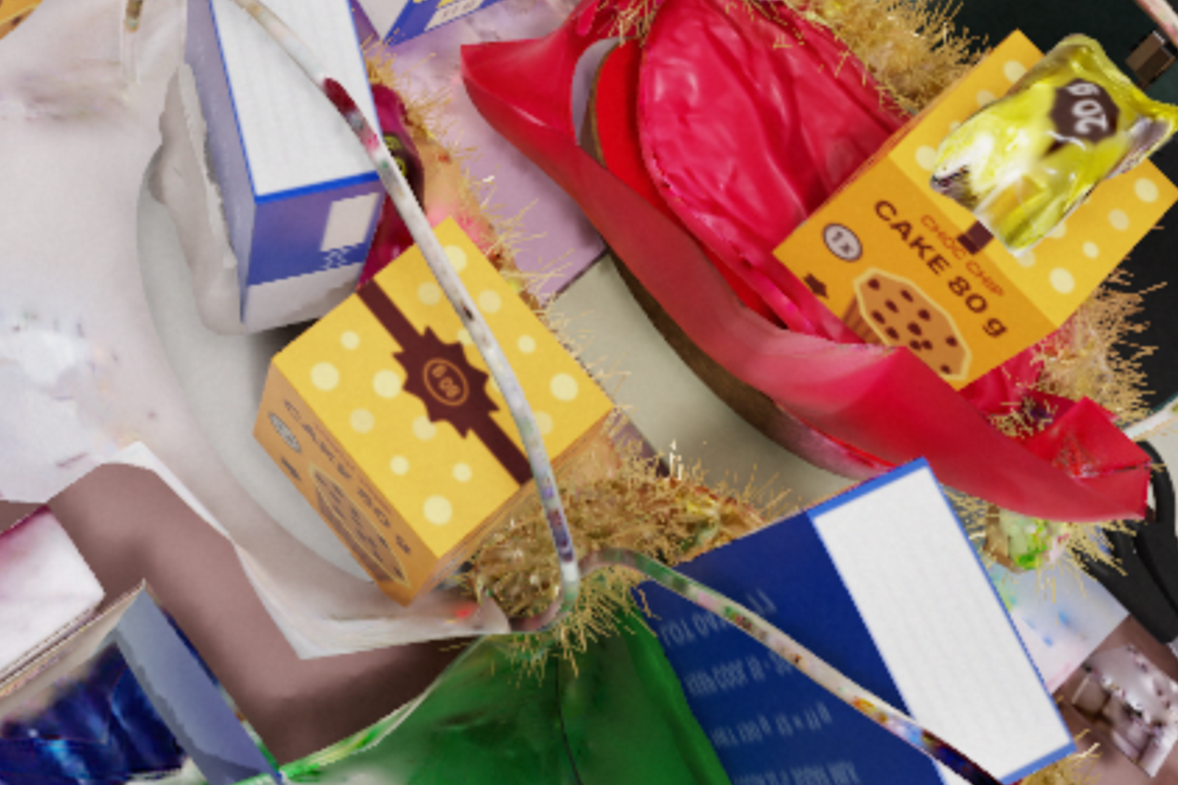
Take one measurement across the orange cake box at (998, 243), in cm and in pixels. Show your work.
Real size ≈ 8.7 cm
Edges: (892, 137), (1070, 315)
Apparent size = √((1070 - 892)² + (315 - 137)²) = 252 px
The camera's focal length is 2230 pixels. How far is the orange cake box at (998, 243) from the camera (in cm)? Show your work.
Depth = focal length · real size / apparent size = 2230 · 8.7 / 252 = 77.0 cm
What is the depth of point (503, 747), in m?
0.788
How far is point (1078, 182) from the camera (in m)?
0.780
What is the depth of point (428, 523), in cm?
71.6
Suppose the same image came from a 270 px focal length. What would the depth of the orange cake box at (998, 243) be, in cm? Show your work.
Depth = focal length · real size / apparent size = 270 · 8.7 / 252 = 9.3 cm
